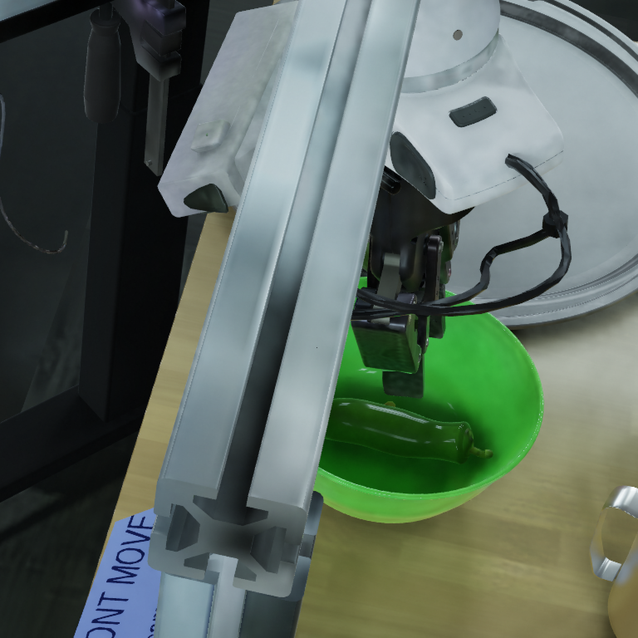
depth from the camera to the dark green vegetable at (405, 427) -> 1093 millimetres
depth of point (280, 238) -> 582 millimetres
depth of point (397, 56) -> 649 millimetres
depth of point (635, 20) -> 2706 millimetres
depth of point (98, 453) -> 2061 millimetres
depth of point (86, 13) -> 2557 millimetres
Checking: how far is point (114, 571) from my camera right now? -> 1038 millimetres
